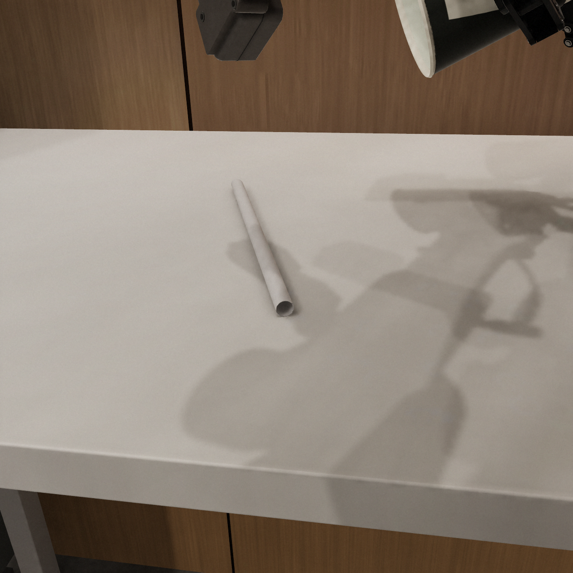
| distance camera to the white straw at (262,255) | 36.8 cm |
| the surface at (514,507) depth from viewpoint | 21.5 cm |
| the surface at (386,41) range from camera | 61.8 cm |
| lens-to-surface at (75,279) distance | 36.7 cm |
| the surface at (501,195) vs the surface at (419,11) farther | the surface at (501,195) |
